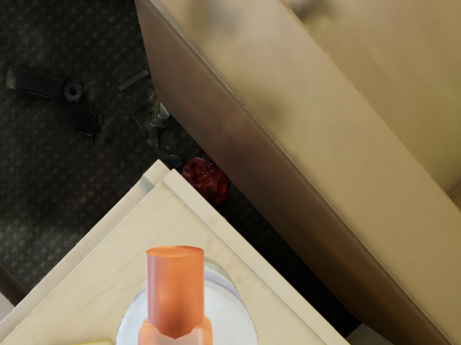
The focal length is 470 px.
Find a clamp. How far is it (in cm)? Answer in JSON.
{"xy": [35, 81], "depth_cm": 113.3}
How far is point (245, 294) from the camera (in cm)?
46.8
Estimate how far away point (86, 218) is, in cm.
119.1
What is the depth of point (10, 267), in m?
1.198
